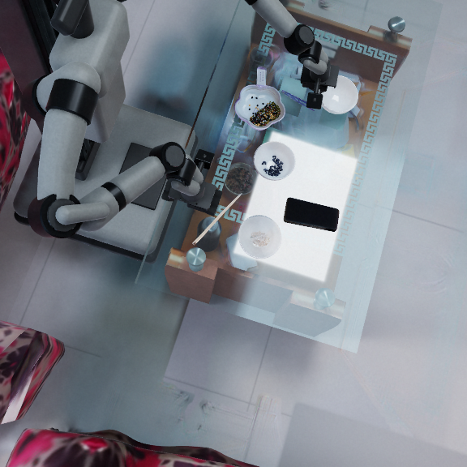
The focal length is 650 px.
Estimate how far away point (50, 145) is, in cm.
121.8
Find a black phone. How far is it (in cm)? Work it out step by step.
Position in the image: (301, 208)
Edge pixels: (284, 209), (338, 220)
Size in pixels = √((338 - 284)² + (220 - 209)²) = 55 px
Real size ≈ 15.9 cm
Distance from the camera = focal length · real size / size in pixels = 650 · 15.9 / 55 = 187.9 cm
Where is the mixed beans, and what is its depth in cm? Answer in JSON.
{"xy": [276, 117], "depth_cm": 194.0}
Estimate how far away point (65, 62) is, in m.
1.337
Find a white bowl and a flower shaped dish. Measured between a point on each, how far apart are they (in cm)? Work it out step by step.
White bowl: pixel (263, 156), depth ≈ 189.5 cm
Flower shaped dish: pixel (267, 91), depth ≈ 196.4 cm
Gap in the image plane ≈ 20.5 cm
Depth gap = 196.4 - 189.5 = 6.9 cm
Distance = √(gap in the image plane² + depth gap²) = √(20.5² + 6.9²) = 21.6 cm
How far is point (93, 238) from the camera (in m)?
2.083
